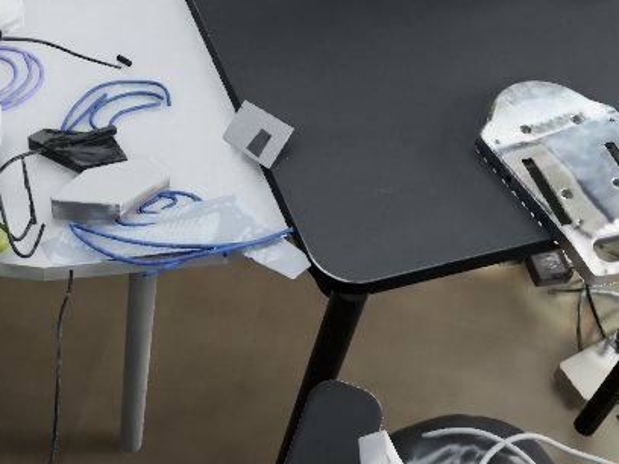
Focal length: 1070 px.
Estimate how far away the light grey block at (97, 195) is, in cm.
116.7
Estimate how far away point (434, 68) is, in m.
1.32
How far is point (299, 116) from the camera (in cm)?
124.6
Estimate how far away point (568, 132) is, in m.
1.25
